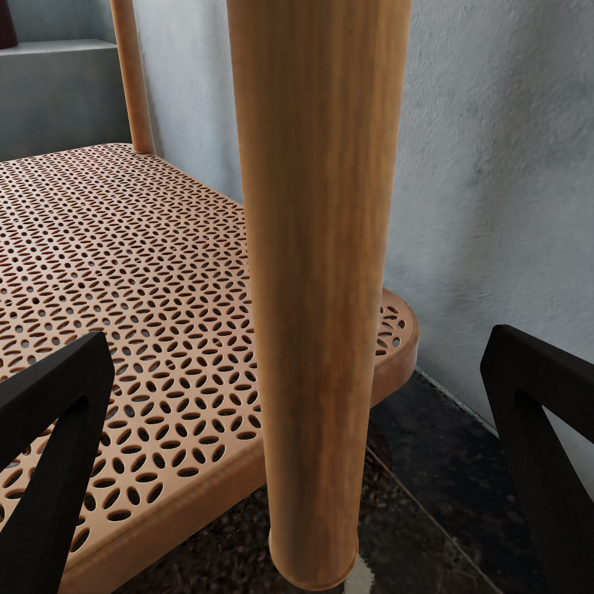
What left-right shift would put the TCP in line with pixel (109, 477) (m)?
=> Left by 0.116 m.
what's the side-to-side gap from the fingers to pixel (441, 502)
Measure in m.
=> Right by 0.150 m.
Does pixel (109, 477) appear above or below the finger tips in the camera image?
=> Below.
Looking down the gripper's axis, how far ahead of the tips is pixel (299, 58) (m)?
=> 0.012 m.
